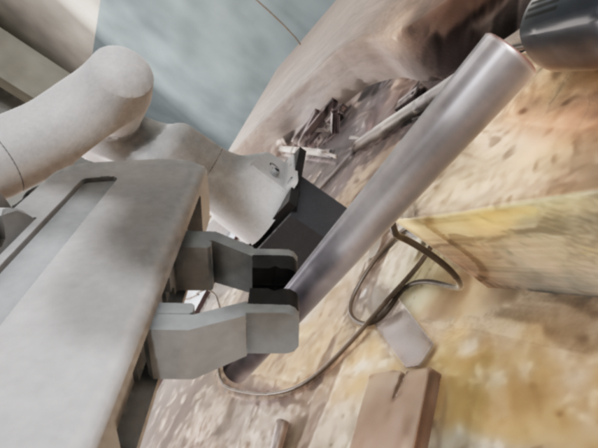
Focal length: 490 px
depth of the grey flat metal strip near (x=413, y=349)
Answer in inches.
=> 21.7
the depth at the long grey pipe near (x=403, y=116) in inches?
=> 38.3
From where this photo was taken, how far away is the metal rod near (x=277, y=439) in inches?
=> 26.8
How far away does the power cord near (x=424, y=250) sit from the point where this was shot in inches?
=> 17.9
Could you estimate how far the spot at pixel (x=406, y=96) is from the camera in inches?
=> 40.0
What distance is the spot at pixel (x=0, y=301) from the camera at in inches?
=> 5.9
